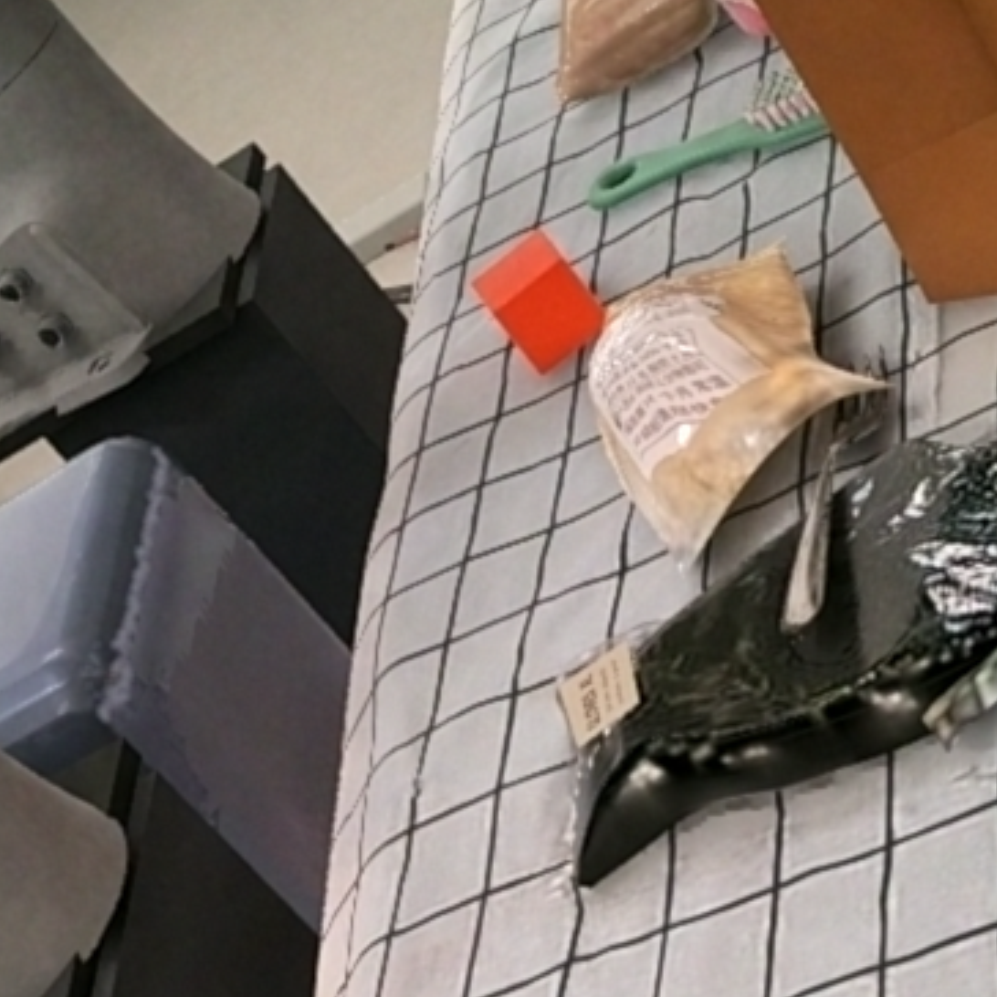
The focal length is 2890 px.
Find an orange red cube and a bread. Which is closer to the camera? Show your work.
Orange red cube: at (549, 330), depth ≈ 116.2 cm
Bread: at (724, 395), depth ≈ 98.7 cm
Depths: 98.7 < 116.2
Closer: bread
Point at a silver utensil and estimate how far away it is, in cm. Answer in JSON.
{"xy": [806, 571], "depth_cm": 89.5}
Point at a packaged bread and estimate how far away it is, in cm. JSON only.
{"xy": [614, 42], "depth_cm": 130.4}
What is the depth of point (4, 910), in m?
1.041
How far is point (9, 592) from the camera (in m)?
1.289
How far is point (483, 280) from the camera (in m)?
1.177
